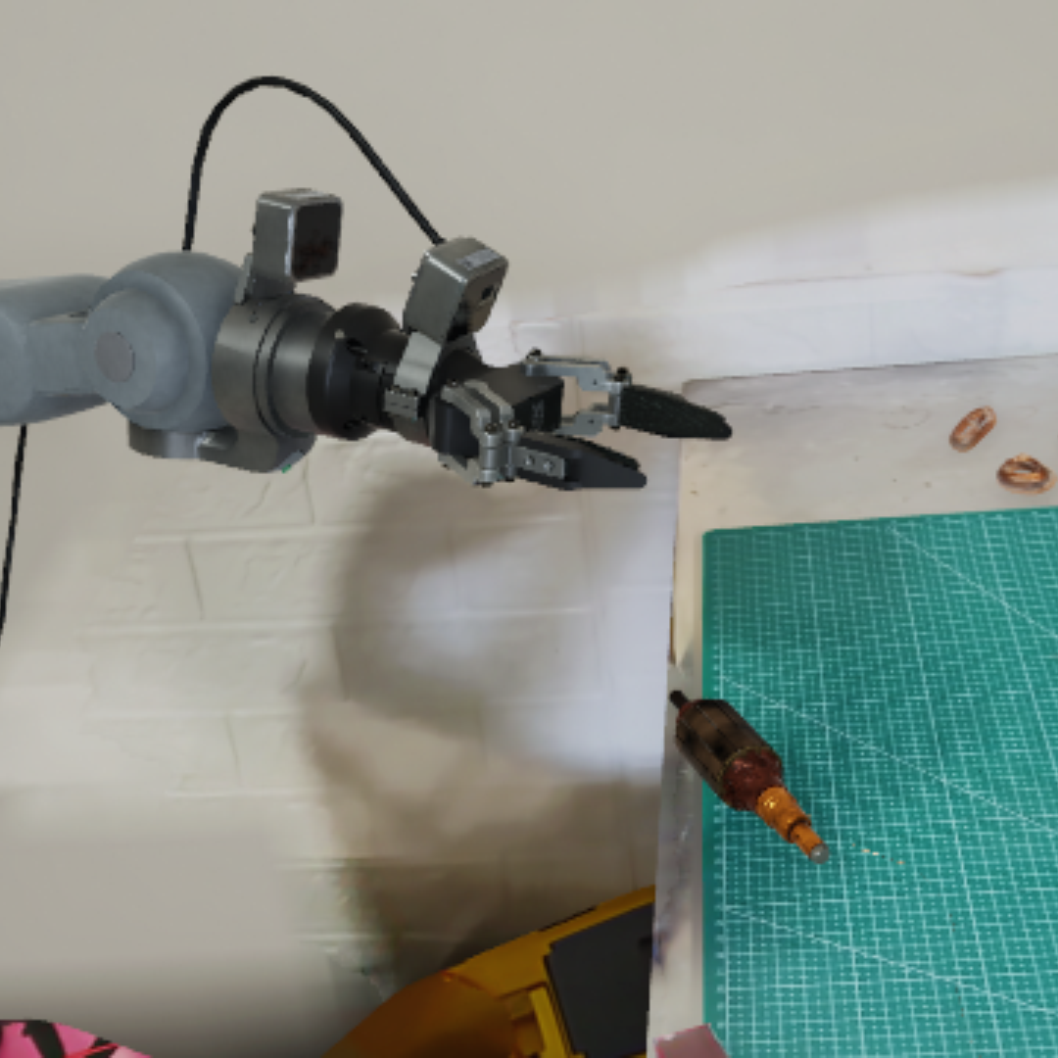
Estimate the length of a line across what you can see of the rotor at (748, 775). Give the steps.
True span ≈ 3.2 cm
Endpoints: (723, 801), (775, 749)
Span in the image = √((775 - 723)² + (801 - 749)²) = 74 px
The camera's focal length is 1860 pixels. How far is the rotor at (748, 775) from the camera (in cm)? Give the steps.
Depth = focal length · true span / span in the image = 1860 · 3.2 / 74 = 80.4 cm
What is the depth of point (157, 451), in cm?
97.0
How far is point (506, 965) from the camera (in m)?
1.41
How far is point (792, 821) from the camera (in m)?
0.78
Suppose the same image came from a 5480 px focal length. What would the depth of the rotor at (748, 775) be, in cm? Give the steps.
Depth = focal length · true span / span in the image = 5480 · 3.2 / 74 = 237.0 cm
